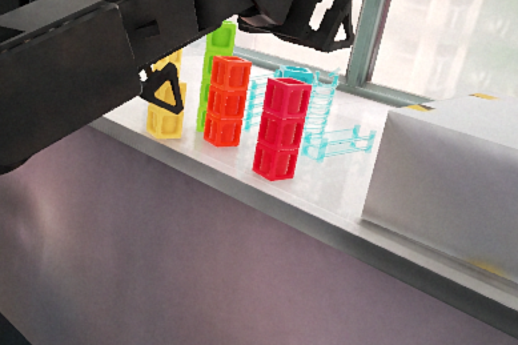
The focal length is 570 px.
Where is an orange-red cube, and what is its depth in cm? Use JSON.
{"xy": [240, 71], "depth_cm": 86.2}
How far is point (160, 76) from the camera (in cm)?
80.5
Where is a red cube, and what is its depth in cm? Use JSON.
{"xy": [269, 163], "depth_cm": 79.3}
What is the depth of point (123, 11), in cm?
49.7
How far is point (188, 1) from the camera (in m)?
0.542
